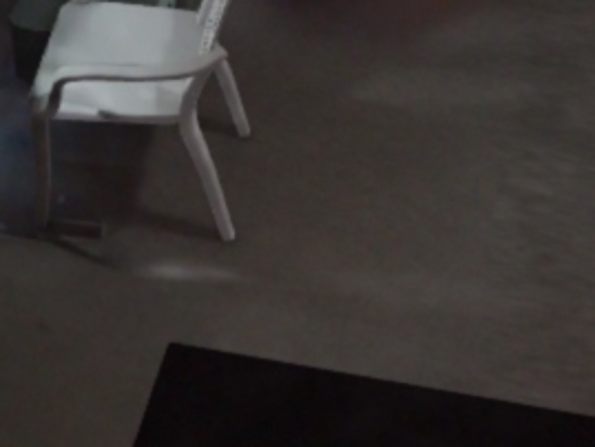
depth at point (32, 100) = 332 cm
point (133, 71)–the white plastic chair near (102, 85) distance = 26 cm
point (133, 71) depth = 314 cm
Distance (point (149, 49), point (127, 107)) = 24 cm
the white plastic chair near (102, 85) camera range = 337 cm
